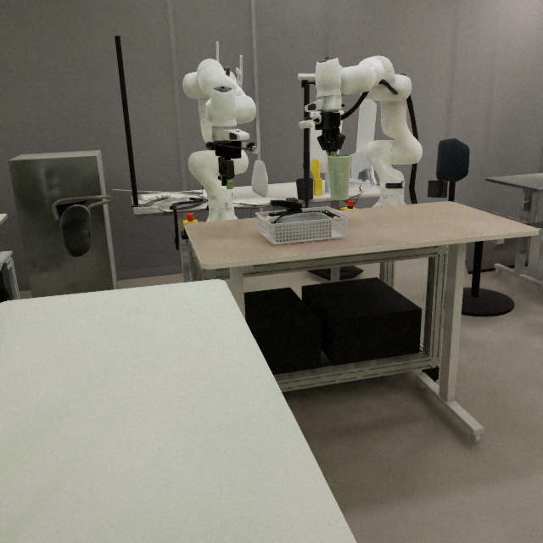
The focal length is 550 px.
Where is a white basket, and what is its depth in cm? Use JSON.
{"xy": [265, 233], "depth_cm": 194.7}
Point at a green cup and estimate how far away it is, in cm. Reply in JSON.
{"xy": [341, 174], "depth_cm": 197.2}
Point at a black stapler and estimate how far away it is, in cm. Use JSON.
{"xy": [281, 205], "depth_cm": 196.7}
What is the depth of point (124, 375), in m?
1.035
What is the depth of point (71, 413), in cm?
91.4
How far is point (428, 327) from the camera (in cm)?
258.9
